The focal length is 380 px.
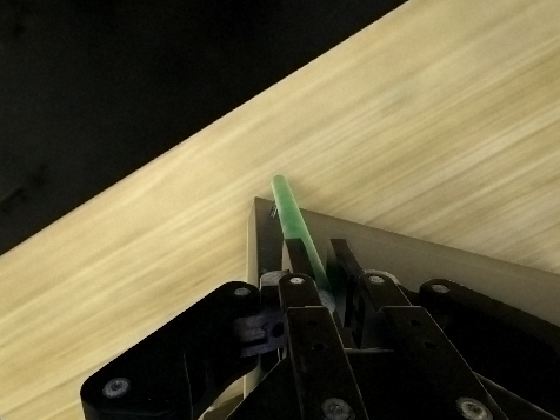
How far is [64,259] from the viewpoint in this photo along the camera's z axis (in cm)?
38.8

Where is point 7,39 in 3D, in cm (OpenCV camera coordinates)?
(-65.8, -41.0, 90.5)

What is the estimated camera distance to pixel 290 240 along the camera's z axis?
6.38 inches

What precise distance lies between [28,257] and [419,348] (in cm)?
42.2

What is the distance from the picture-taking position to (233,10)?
0.930m

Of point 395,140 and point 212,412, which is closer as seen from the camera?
point 395,140

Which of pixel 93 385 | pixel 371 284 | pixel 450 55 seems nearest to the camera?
pixel 93 385

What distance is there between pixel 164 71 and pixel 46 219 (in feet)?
1.770

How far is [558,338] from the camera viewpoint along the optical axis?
9.8 centimetres

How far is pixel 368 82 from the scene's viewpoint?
0.360m

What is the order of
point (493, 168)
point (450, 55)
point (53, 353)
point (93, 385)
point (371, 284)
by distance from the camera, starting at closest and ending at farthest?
1. point (93, 385)
2. point (371, 284)
3. point (450, 55)
4. point (493, 168)
5. point (53, 353)

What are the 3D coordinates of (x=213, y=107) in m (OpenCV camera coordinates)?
(-0.174, -0.264, 0.994)

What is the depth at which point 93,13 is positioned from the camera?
0.905 metres

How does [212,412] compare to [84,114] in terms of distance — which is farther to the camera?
[84,114]

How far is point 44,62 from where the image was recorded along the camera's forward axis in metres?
0.927

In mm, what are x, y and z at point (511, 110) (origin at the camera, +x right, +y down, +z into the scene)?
(217, -93, 378)

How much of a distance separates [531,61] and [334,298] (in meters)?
0.341

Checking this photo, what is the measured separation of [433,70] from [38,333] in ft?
1.639

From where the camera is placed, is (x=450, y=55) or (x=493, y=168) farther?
(x=493, y=168)

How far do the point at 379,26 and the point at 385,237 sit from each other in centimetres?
18.7

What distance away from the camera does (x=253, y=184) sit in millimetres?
380

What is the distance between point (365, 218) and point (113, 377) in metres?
0.346

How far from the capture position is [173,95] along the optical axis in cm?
97.7
